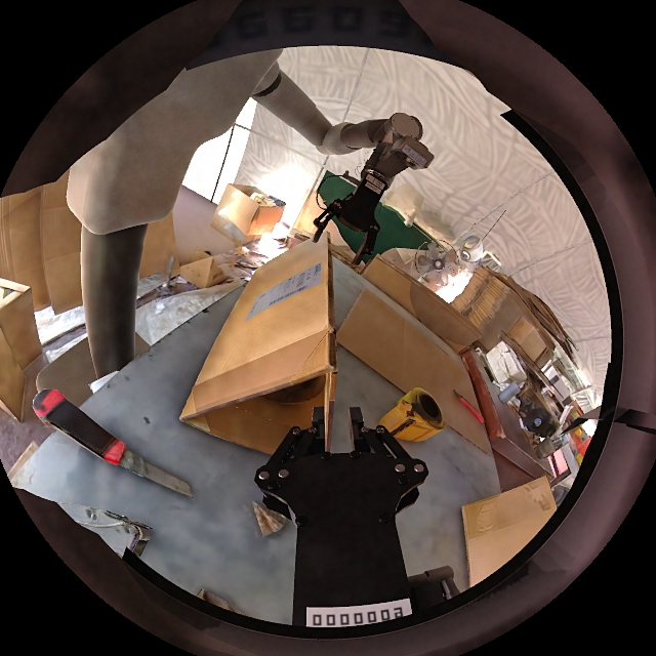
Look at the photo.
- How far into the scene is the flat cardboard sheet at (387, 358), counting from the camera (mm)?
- ~661 mm
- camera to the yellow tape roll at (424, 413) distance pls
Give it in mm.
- ~460 mm
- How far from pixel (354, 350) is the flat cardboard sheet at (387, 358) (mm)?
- ~128 mm
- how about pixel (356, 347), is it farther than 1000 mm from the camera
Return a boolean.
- false
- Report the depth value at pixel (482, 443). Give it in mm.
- ~622 mm
